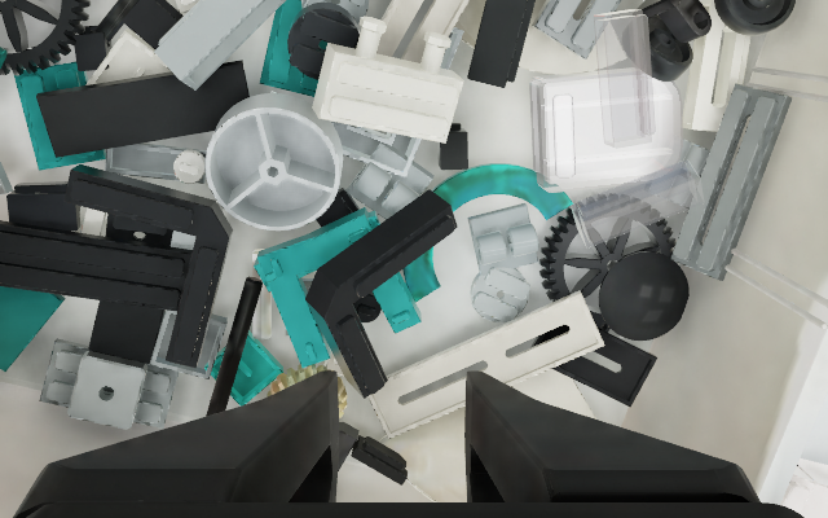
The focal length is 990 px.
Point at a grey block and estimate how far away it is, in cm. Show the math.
Location: (93, 380)
Edge pixels: (46, 372), (169, 406)
Size in pixels = √((169 − 46)² + (406 − 372)²) = 128 px
Actual size ≈ 3.2 cm
Depth = focal length × actual size / size in pixels = 990 × 3.2 / 128 = 24.8 cm
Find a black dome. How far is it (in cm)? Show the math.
Location: (631, 311)
Edge pixels: (599, 295), (689, 295)
Size in pixels = 689 − 599 = 90 px
Actual size ≈ 2.5 cm
Depth = focal length × actual size / size in pixels = 990 × 2.5 / 90 = 27.5 cm
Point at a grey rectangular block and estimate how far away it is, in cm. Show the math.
Location: (190, 64)
Edge pixels: (196, 3), (239, 46)
Size in pixels = √((239 − 196)² + (46 − 3)²) = 61 px
Actual size ≈ 1.3 cm
Depth = focal length × actual size / size in pixels = 990 × 1.3 / 61 = 21.1 cm
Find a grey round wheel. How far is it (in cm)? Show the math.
Location: (261, 134)
Edge pixels: (211, 140), (340, 183)
Size in pixels = √((340 − 211)² + (183 − 140)²) = 136 px
Actual size ≈ 3.2 cm
Depth = focal length × actual size / size in pixels = 990 × 3.2 / 136 = 23.3 cm
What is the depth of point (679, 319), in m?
0.27
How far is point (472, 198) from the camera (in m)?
0.26
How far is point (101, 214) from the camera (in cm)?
24.7
